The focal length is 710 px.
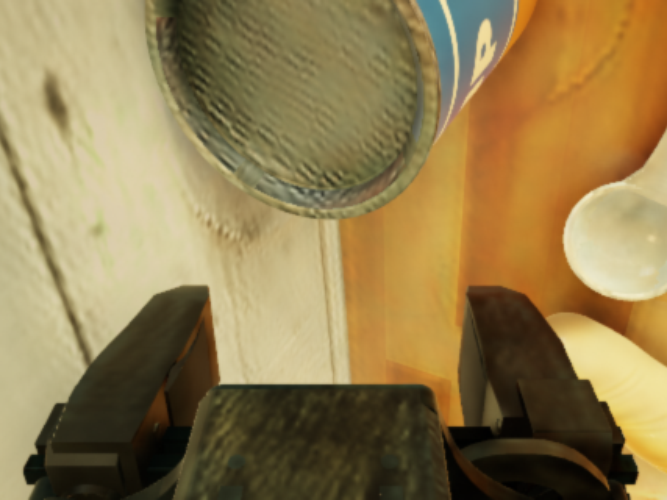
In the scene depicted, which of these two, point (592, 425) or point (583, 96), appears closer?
point (592, 425)

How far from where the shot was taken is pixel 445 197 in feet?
0.786

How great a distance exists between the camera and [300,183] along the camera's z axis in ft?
0.532

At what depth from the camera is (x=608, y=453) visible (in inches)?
4.20

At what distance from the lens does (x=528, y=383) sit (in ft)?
0.383

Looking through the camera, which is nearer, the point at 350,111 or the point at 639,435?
the point at 350,111

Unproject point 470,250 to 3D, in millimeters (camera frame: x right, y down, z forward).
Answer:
(48, 0, 248)

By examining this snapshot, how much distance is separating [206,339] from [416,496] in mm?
82

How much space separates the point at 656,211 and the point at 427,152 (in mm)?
102

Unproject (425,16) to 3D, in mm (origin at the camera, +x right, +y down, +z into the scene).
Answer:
(16, -42, 125)

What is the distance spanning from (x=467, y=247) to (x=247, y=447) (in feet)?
0.591

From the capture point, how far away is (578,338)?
22.7 centimetres

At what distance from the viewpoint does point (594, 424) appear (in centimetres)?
10.8

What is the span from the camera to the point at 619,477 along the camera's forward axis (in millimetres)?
113

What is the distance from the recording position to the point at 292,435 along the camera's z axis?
0.079 m

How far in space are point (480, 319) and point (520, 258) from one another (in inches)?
4.36
